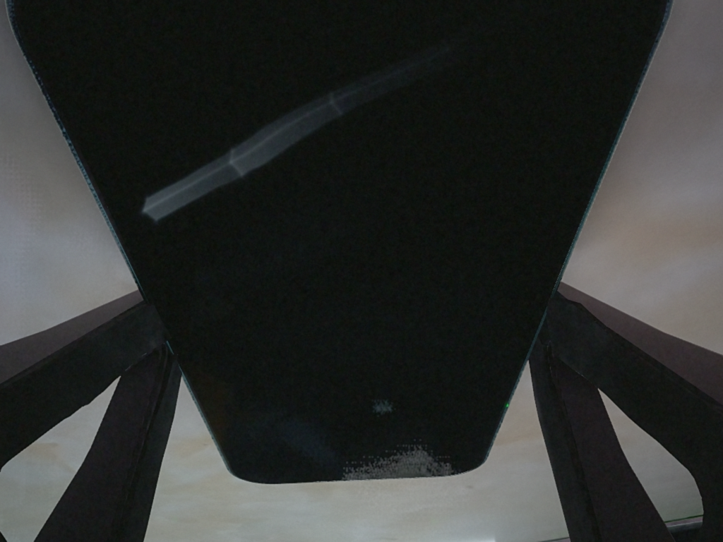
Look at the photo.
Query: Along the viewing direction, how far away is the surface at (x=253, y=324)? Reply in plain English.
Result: Maybe 0.103 metres.
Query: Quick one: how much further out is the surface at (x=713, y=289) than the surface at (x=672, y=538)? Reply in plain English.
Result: Close to 0.039 metres.
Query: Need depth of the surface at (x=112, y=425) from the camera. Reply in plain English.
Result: 0.099 metres, roughly.
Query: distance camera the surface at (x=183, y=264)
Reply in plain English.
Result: Around 0.090 metres.
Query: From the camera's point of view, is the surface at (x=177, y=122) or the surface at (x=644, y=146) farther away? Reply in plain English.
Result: I think the surface at (x=644, y=146).
